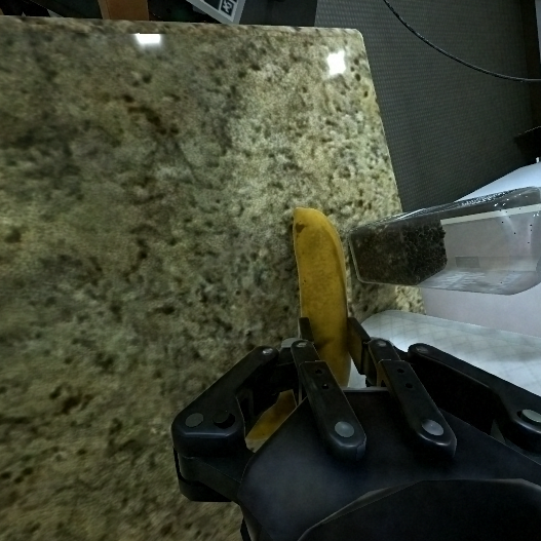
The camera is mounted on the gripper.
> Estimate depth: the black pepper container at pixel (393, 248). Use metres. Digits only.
0.183
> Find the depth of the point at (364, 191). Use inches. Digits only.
9.2
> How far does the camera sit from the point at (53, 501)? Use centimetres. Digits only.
14.2
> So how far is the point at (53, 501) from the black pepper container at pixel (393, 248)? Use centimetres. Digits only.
27.3
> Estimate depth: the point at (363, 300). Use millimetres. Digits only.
238
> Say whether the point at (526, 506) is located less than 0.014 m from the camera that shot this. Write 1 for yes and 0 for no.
0
